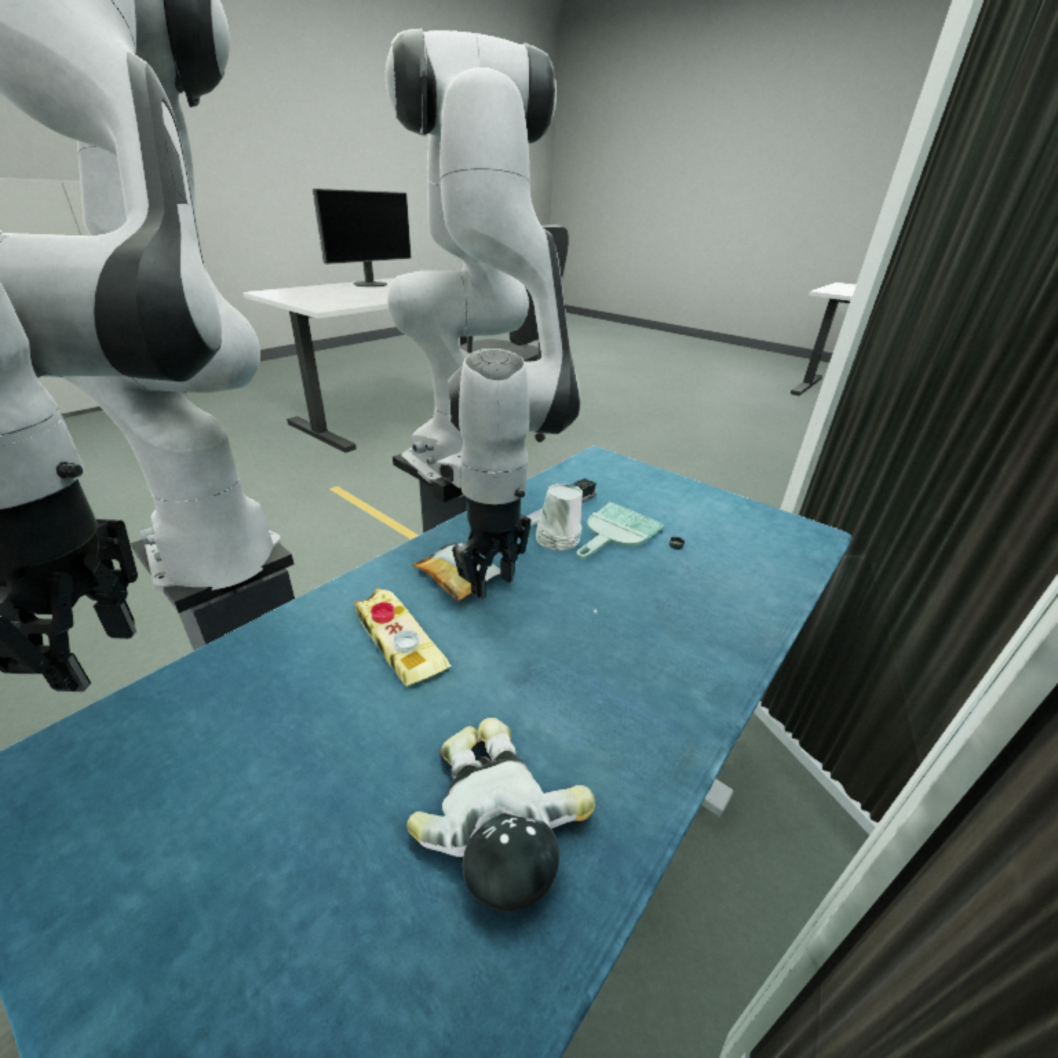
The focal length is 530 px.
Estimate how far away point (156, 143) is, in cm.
39.3
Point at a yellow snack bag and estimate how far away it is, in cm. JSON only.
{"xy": [416, 671], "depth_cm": 65.8}
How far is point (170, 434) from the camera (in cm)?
67.6
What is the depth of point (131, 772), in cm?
54.9
